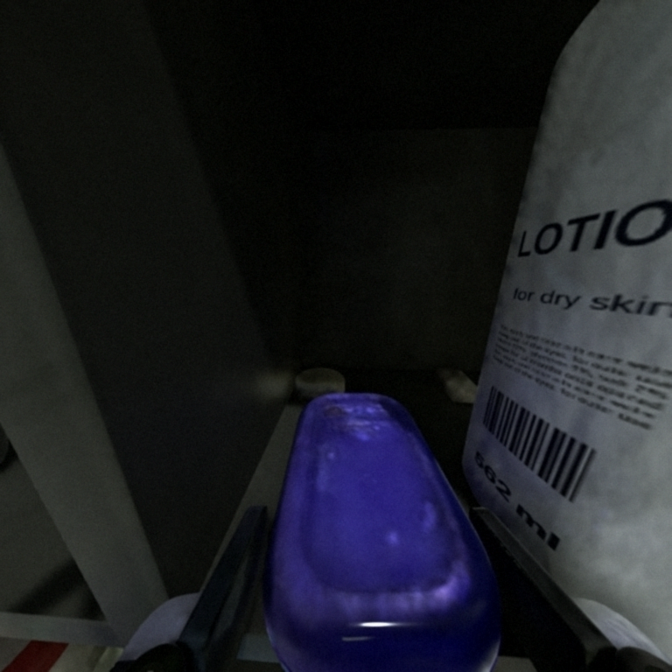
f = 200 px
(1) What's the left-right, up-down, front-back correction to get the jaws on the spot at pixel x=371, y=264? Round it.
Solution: Right 3 cm, up 15 cm, forward 12 cm.
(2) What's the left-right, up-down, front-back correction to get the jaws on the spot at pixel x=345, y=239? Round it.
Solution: Left 0 cm, up 18 cm, forward 12 cm.
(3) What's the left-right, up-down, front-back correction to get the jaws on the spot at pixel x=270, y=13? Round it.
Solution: Left 5 cm, up 24 cm, forward 1 cm.
